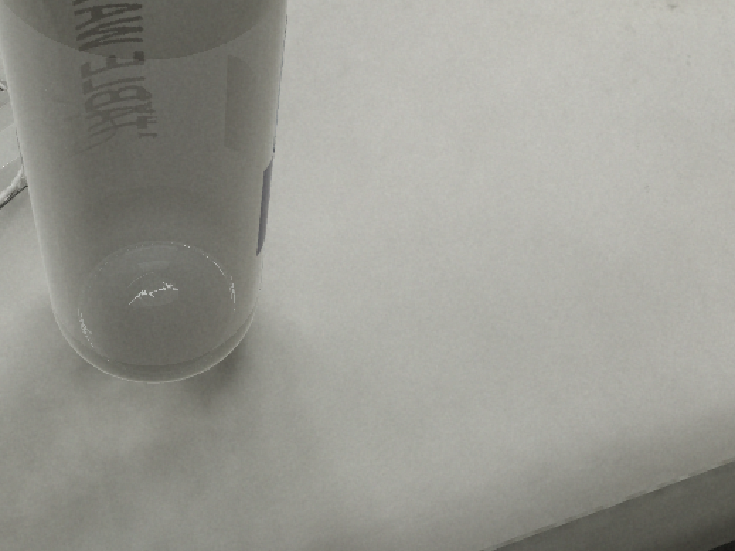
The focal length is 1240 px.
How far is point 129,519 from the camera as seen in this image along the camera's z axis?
436 mm

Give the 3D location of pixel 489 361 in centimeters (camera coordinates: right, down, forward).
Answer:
(4.7, 3.3, 47.9)

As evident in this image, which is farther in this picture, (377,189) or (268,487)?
(377,189)

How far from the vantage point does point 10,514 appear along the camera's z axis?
43.3 centimetres

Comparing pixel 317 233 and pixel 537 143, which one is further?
pixel 537 143

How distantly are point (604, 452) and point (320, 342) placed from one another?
115 mm

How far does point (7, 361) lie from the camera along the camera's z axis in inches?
18.08

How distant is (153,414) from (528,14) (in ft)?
0.834

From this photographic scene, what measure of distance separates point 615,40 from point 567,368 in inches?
6.86

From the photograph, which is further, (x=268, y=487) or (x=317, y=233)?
(x=317, y=233)

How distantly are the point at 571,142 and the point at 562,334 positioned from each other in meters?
0.095

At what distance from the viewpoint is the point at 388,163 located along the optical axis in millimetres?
519

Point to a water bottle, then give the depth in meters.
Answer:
(130,225), 0.355 meters

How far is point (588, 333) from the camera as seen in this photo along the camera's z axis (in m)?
0.490

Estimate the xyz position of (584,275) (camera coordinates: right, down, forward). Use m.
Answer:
(0.089, 0.000, 0.503)

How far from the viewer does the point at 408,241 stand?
1.647ft

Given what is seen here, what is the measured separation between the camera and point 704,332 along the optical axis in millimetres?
496

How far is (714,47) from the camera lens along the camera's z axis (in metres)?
0.573
